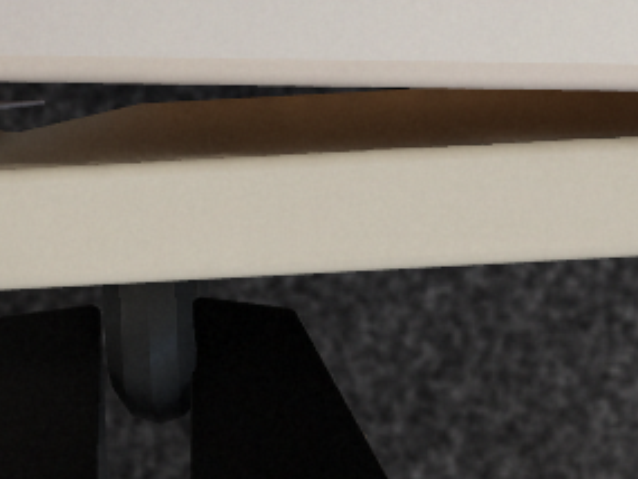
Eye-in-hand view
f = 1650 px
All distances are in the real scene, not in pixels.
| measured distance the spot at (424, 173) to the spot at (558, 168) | 10 mm |
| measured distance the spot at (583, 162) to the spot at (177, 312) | 49 mm |
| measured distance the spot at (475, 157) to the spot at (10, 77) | 35 mm |
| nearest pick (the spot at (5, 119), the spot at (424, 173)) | The spot at (424, 173) |
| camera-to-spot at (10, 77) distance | 110 mm |
